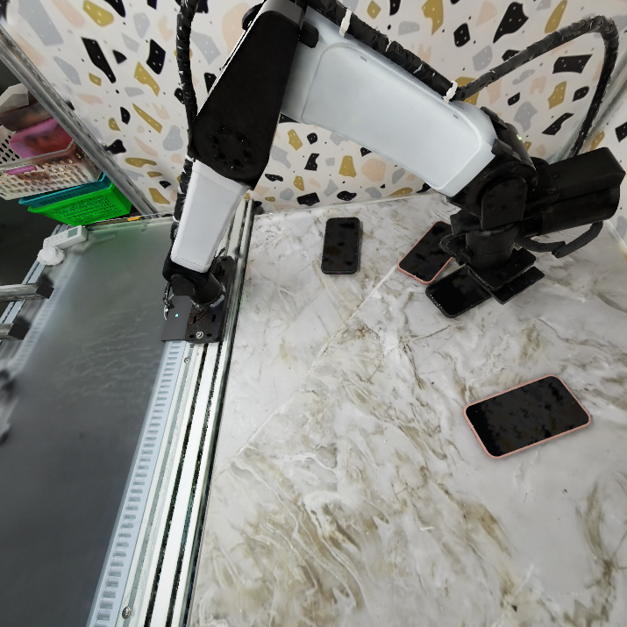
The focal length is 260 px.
From the phone at (490, 420), how far is the surface at (469, 503) (cm)? Answer in JSON. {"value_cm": 11.3}
I wonder if the phone at (490, 420) is further away from the camera than the surface at (10, 420). Answer in JSON. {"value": false}
Pick the nearer of the surface at (536, 449) and the surface at (374, 252). Answer in JSON. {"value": "surface at (536, 449)"}
Please identify which of the surface at (227, 371) and the surface at (166, 516) is nearest the camera. Answer in JSON. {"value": "surface at (166, 516)"}
Identify whichever of the surface at (469, 503) and the surface at (146, 258) lies farther from the camera. Answer in JSON. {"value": "surface at (146, 258)"}
